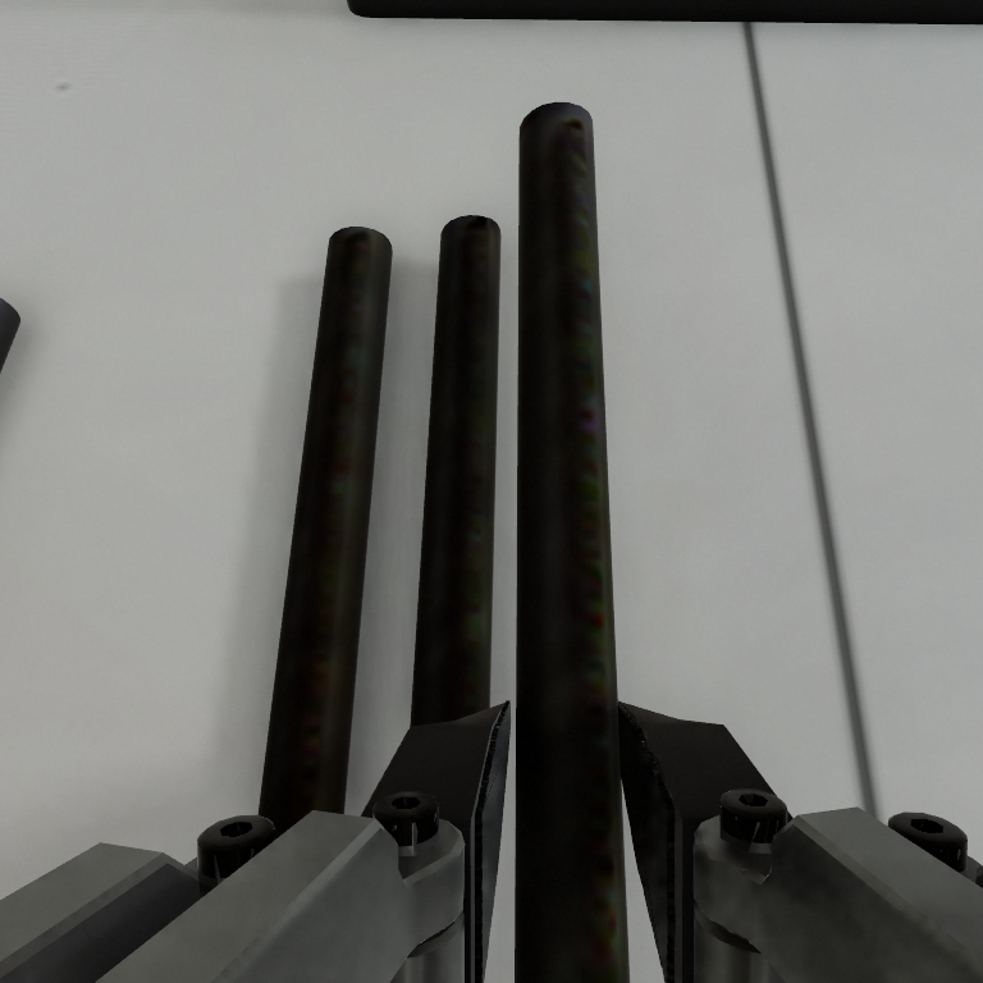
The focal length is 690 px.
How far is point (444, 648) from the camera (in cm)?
14.7
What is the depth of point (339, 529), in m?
0.16
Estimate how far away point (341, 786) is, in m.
0.14
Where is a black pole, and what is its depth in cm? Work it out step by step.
Pixel: (579, 593)
Edge pixels: (517, 542), (611, 542)
Size in the image = 611 - 517 = 94 px
True size ~ 1.7 cm
Distance = focal length * true size / size in the image = 690 * 1.7 / 94 = 12.5 cm
